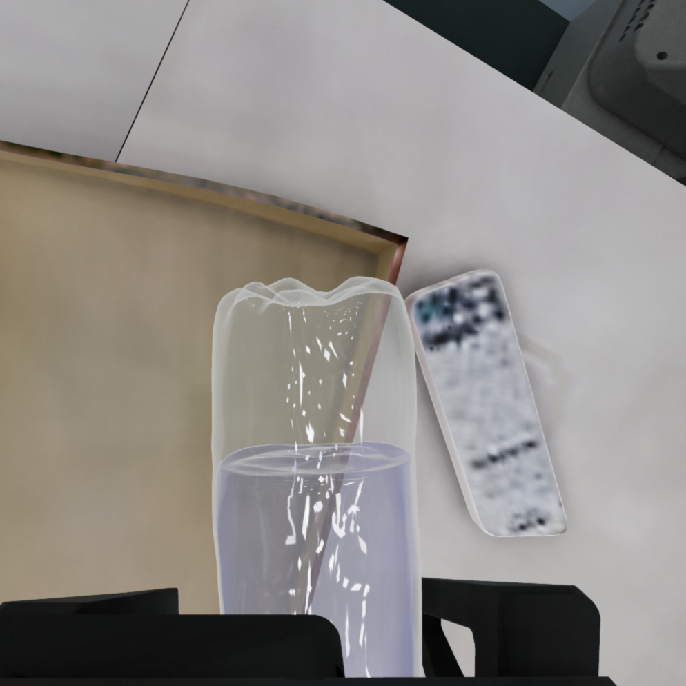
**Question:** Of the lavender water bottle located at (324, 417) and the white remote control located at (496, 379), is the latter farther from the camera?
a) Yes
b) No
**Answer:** a)

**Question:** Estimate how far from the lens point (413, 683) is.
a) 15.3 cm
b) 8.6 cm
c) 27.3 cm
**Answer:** b)

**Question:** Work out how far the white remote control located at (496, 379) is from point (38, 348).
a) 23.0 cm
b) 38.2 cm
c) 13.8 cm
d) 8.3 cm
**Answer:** a)

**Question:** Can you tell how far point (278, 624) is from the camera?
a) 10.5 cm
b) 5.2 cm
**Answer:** a)

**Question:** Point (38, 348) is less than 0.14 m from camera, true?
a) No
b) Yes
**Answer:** a)

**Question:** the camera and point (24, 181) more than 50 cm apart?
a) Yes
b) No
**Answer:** b)

